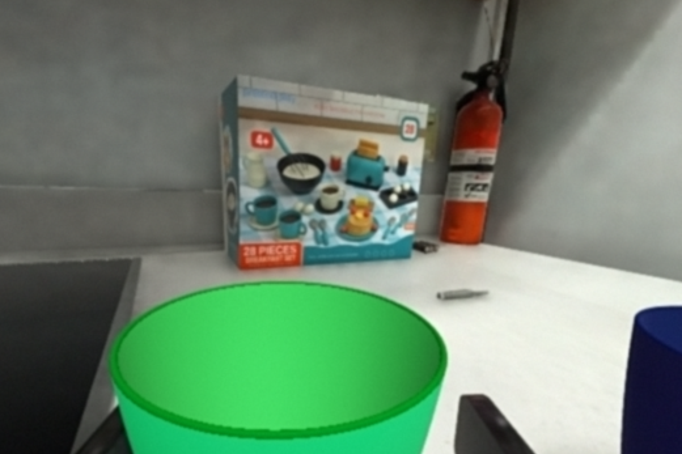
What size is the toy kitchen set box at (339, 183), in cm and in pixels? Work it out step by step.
Real size ≈ 30.3 cm
Edge pixels: (221, 170), (418, 192)
Apparent size = √((418 - 221)² + (192 - 170)²) = 198 px
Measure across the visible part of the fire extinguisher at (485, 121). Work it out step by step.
Real size ≈ 9.1 cm
Edge pixels: (455, 118), (503, 124)
Apparent size = √((503 - 455)² + (124 - 118)²) = 48 px
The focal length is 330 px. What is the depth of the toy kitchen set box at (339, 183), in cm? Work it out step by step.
Depth = focal length · real size / apparent size = 330 · 30.3 / 198 = 50.5 cm
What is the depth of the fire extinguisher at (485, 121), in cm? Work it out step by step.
Depth = focal length · real size / apparent size = 330 · 9.1 / 48 = 62.6 cm
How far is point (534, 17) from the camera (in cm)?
66.2
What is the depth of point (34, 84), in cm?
44.1
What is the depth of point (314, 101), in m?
0.423
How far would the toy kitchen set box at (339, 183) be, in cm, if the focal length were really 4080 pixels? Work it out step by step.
Depth = focal length · real size / apparent size = 4080 · 30.3 / 198 = 624.4 cm
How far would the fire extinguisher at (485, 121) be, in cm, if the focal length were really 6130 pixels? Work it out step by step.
Depth = focal length · real size / apparent size = 6130 · 9.1 / 48 = 1162.1 cm
